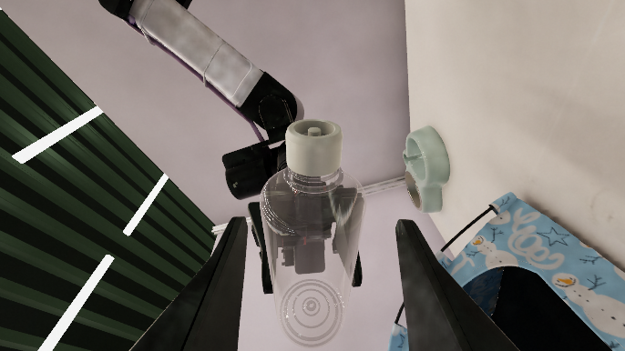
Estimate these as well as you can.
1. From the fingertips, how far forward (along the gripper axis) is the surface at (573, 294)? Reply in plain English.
2.3 centimeters along the approach axis.
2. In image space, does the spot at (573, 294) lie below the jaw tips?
Yes.
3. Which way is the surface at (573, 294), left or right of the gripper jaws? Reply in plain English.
Should be right.
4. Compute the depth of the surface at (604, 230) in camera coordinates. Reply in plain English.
23.0 centimeters, roughly.
